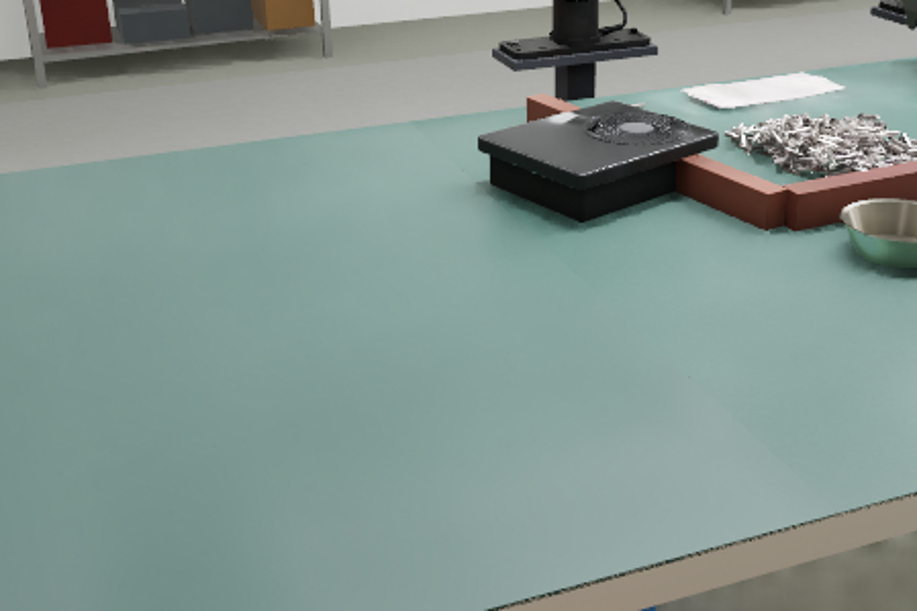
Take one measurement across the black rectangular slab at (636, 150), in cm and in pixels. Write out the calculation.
Physical size ~ 22.2 cm
Edges: (496, 187), (713, 130)
Size in pixels = sqrt((713 - 496)**2 + (187 - 130)**2) = 224 px
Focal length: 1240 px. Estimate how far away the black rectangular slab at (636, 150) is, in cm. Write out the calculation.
Distance = focal length * physical size / size in pixels = 1240 * 22.2 / 224 = 122.9 cm
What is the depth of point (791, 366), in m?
0.902
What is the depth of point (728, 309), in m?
0.988
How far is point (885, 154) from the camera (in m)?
1.275
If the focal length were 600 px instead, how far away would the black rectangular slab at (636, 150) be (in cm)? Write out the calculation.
Distance = focal length * physical size / size in pixels = 600 * 22.2 / 224 = 59.5 cm
